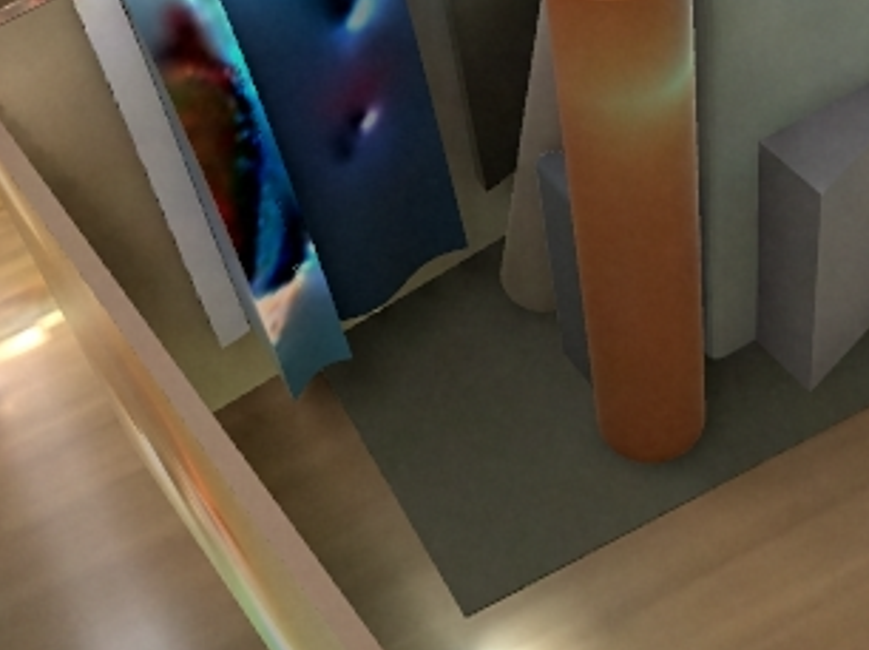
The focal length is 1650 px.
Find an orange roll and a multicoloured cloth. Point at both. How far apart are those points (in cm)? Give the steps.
Orange roll: pixel (648, 273), depth ≈ 134.2 cm
Multicoloured cloth: pixel (251, 177), depth ≈ 135.1 cm
Difference across the image ≈ 33.4 cm
Depth difference = 135.1 − 134.2 = 0.9 cm
Total distance = √(difference across the image² + depth difference²) = √(33.4² + 0.9²) = 33.4 cm
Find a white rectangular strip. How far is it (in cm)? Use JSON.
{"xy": [115, 35], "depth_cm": 127.7}
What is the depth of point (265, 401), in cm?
166.5
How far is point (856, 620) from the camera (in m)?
1.46
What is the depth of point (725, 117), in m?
1.37
